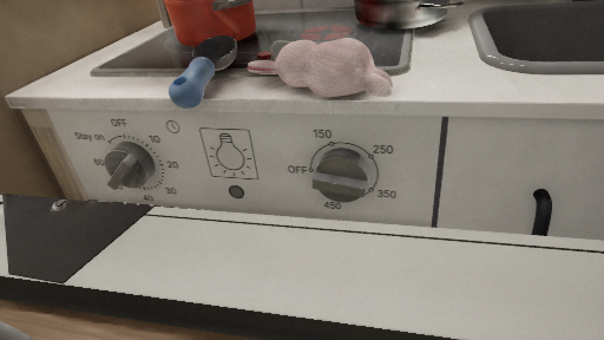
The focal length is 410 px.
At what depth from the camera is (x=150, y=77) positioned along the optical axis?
338 millimetres

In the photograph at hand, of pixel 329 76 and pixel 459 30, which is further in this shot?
pixel 459 30

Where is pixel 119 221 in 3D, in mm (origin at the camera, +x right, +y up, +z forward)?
(-100, -28, 222)

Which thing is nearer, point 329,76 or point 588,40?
point 329,76

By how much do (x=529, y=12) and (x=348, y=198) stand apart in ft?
0.889

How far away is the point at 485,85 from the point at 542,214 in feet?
0.293

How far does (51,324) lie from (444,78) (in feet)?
0.878

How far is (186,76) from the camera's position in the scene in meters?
0.274

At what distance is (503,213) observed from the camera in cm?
28.5

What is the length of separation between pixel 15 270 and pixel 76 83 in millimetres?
199

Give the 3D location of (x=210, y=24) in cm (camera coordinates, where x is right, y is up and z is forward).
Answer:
(-8.3, 13.1, 36.6)

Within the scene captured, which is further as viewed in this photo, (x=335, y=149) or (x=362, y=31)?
(x=362, y=31)

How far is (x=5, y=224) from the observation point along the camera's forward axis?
230mm

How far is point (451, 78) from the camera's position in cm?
27.4

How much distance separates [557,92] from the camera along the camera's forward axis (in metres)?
0.240

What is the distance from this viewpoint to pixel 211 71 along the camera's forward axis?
0.293 metres

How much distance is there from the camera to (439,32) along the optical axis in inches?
14.28

